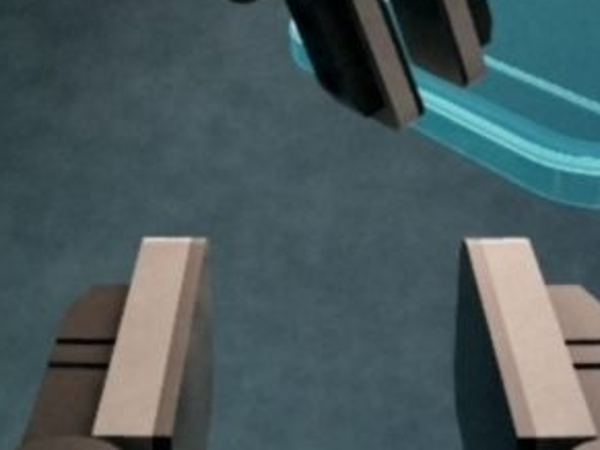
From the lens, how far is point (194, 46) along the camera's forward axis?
47.2 centimetres

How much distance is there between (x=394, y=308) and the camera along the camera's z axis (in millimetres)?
413

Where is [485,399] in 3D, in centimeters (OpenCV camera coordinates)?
(1.8, 1.6, 13.6)

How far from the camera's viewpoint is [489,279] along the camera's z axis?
14.0 centimetres

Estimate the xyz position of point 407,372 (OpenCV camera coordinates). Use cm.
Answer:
(3.0, 4.1, 40.1)

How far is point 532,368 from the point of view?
0.127m

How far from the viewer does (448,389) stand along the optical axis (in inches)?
15.69

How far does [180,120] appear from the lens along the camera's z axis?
45.3cm

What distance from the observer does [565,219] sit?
43.2cm

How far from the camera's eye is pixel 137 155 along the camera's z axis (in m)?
0.445

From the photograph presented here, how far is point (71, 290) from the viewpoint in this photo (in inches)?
16.40
